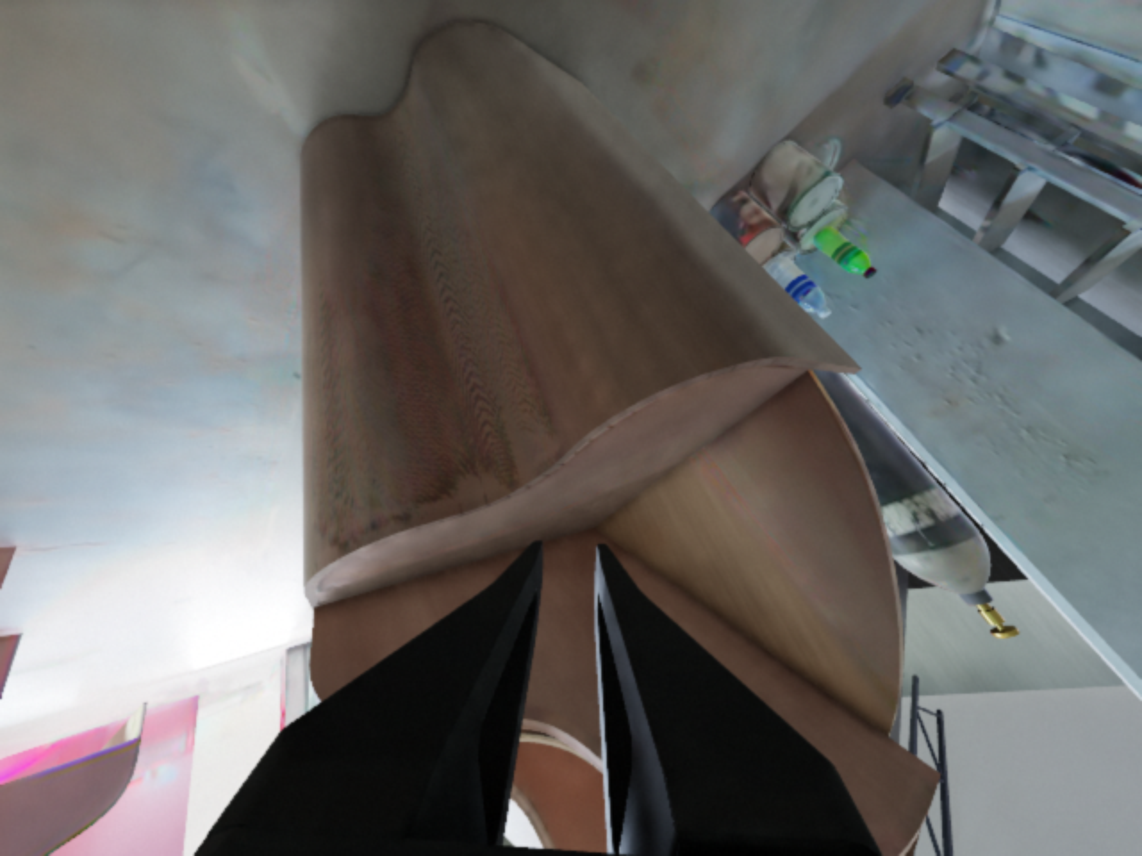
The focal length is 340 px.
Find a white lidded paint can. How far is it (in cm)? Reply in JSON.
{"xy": [787, 181], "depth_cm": 97.9}
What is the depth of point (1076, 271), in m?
0.88
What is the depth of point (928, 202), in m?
1.21
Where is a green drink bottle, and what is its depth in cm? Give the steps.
Location: (859, 261)
Opposite edges: (817, 232), (865, 269)
Apparent size = √((865 − 817)² + (269 − 232)²) = 61 px
Actual size ≈ 19.5 cm
Distance = focal length × actual size / apparent size = 340 × 19.5 / 61 = 108.7 cm
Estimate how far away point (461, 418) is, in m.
0.34
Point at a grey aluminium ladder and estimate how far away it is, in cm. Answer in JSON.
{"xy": [1114, 184], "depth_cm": 74.9}
